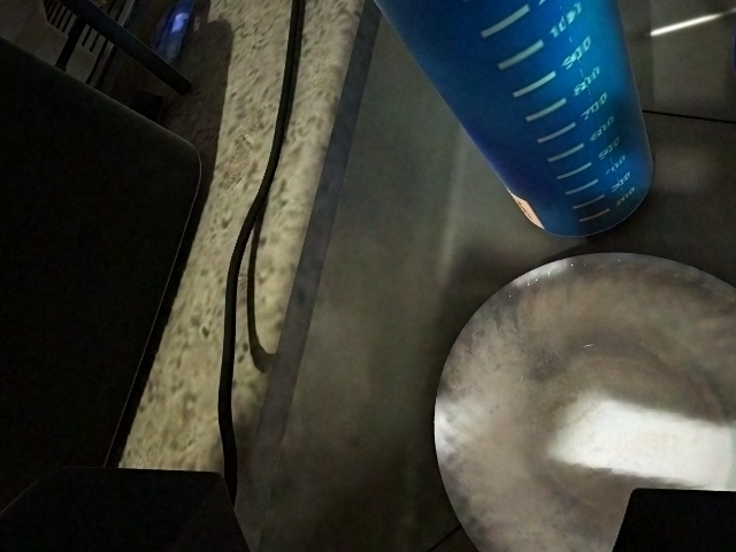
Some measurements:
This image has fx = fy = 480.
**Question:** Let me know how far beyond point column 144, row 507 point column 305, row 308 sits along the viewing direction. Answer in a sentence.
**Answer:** The difference in camera distance, point column 305, row 308 minus point column 144, row 507, is 7.8in.

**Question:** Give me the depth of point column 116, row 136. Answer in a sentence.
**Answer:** The camera's distance to point column 116, row 136 comes out to 10.1in.

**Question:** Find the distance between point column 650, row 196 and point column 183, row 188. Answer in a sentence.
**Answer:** The vector from point column 650, row 196 to point column 183, row 188 has a length of 11.5in.

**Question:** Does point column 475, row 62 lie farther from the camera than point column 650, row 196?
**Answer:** No.

